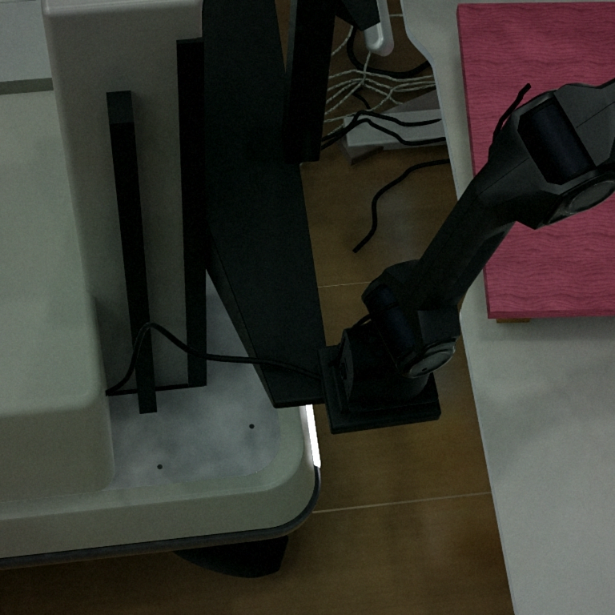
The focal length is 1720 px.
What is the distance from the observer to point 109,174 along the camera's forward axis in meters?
1.817

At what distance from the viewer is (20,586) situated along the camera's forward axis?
2.648 metres

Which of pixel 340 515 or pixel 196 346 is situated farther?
pixel 340 515

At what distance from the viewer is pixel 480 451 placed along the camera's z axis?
9.121 ft

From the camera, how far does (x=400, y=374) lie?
5.524 ft

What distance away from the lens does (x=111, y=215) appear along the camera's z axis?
1.901 meters

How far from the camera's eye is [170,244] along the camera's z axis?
1.982 meters

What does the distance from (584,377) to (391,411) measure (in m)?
0.322

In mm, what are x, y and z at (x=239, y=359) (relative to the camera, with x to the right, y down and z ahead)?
(-73, 55, 1843)

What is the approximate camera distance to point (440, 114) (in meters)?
3.004

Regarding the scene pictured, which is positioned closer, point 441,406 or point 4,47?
point 4,47

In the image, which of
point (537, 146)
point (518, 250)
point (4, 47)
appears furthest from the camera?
point (4, 47)

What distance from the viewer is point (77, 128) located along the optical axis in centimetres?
172.6

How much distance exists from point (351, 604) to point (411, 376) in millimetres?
1048

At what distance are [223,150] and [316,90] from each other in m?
0.182

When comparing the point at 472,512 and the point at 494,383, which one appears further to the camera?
the point at 472,512

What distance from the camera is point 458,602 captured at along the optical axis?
2671 mm

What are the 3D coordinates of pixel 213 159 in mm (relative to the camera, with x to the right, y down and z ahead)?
(-107, -169, 1961)

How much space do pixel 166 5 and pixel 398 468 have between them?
4.411 feet

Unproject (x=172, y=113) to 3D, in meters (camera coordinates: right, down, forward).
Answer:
(-0.135, -0.195, 1.724)

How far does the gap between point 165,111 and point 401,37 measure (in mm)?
1457

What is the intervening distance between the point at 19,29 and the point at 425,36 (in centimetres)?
68.0

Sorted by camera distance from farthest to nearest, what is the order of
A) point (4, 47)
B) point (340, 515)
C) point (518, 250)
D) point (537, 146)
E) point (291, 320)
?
point (340, 515) > point (4, 47) > point (518, 250) > point (291, 320) > point (537, 146)
